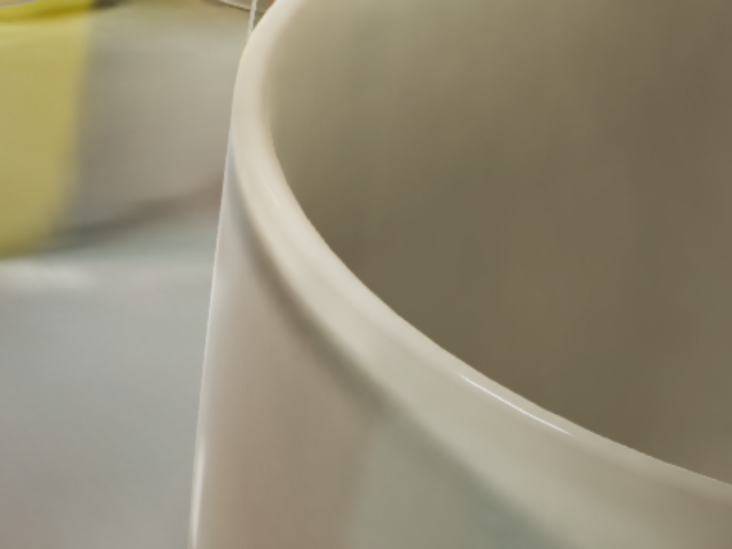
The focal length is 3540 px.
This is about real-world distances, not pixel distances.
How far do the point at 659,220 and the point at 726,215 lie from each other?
11 millimetres

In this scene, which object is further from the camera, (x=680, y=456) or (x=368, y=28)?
(x=680, y=456)

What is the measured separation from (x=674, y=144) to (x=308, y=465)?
0.135 metres

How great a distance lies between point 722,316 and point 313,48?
106mm

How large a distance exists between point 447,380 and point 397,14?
0.113m

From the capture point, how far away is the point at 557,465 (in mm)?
406

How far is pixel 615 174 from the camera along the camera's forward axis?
553mm

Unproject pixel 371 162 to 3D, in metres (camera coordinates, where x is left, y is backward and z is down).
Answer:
(-0.001, -0.523, -0.017)

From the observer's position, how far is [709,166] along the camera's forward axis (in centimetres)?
55.5

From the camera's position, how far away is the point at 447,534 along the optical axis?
42.1cm

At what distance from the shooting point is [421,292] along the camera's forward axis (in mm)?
547

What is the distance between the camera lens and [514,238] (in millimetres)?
552

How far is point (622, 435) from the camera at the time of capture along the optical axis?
0.574 m

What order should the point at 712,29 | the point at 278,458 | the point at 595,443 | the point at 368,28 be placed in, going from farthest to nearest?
the point at 712,29
the point at 368,28
the point at 278,458
the point at 595,443

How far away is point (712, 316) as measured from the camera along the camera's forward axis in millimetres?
568

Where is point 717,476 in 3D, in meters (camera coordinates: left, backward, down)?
(-0.057, -0.576, 0.033)

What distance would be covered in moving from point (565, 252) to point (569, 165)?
1.6 cm

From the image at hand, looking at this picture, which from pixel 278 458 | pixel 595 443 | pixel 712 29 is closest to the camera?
pixel 595 443

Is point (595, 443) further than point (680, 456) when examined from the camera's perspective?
No

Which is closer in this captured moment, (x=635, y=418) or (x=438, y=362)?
(x=438, y=362)

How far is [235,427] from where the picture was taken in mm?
457

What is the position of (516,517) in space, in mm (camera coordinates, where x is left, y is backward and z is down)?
(-18, -413, 28)
